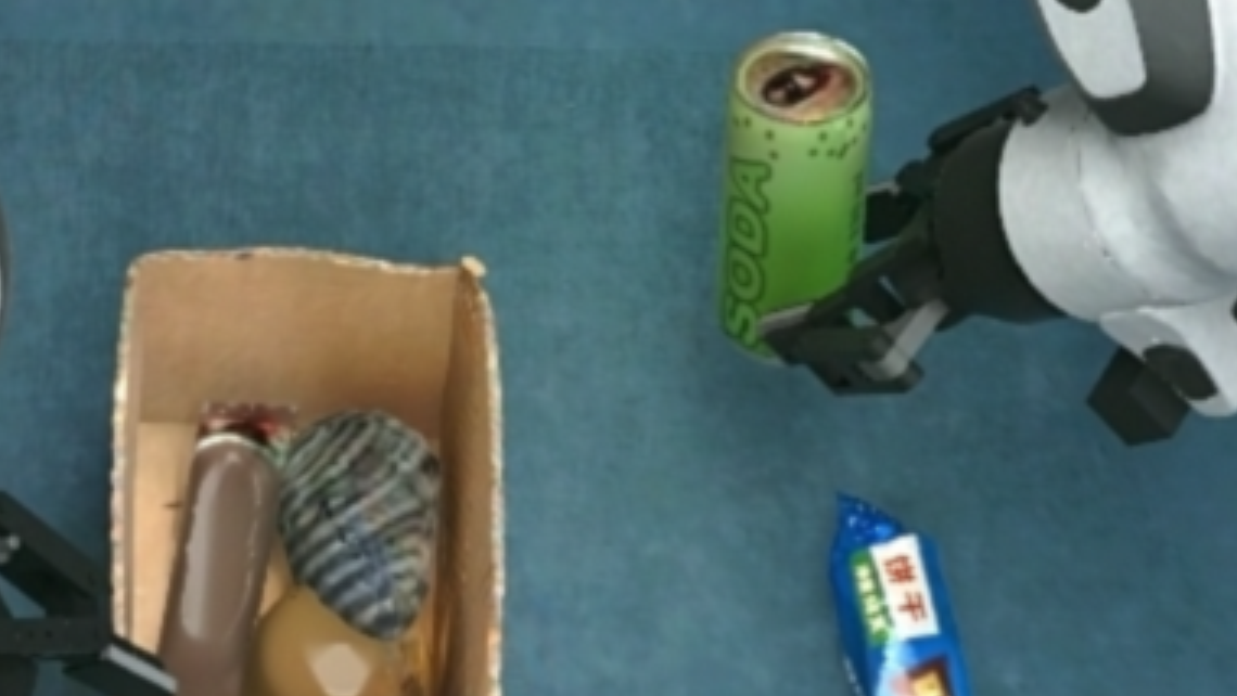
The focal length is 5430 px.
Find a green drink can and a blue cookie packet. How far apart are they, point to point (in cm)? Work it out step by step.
Green drink can: pixel (805, 79), depth ≈ 203.3 cm
Blue cookie packet: pixel (870, 564), depth ≈ 215.4 cm
Difference across the image ≈ 18.9 cm
Depth difference = 215.4 − 203.3 = 12.1 cm
Distance = √(difference across the image² + depth difference²) = √(18.9² + 12.1²) = 22.4 cm
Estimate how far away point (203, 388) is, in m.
2.14
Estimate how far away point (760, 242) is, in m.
2.05
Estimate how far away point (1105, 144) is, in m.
1.89
